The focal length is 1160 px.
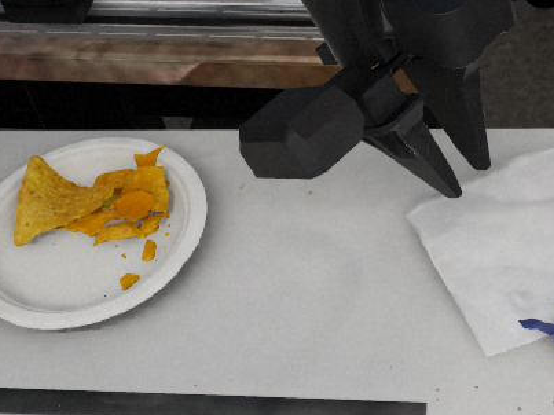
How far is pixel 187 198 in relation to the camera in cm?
72.4

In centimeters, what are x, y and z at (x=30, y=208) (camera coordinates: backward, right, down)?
(-74.3, -15.2, 0.0)

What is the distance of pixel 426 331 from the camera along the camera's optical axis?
64.2cm

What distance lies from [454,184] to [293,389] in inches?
5.54

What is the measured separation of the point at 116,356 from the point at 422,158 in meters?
0.212

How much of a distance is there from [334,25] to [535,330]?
20.2 cm

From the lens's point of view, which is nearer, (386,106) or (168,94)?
(386,106)

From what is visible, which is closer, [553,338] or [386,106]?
[386,106]

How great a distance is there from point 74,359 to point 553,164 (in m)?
0.304

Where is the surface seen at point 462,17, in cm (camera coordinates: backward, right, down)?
(-51.1, 8.3, -8.5)

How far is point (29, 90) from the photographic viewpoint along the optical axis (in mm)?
974

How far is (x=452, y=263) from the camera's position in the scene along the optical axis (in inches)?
26.07

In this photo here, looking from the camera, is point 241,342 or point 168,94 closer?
point 241,342

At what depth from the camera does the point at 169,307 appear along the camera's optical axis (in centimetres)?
68.9

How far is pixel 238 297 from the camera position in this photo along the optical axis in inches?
26.92

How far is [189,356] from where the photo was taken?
0.663 metres

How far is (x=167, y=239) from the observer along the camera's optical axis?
0.721 meters
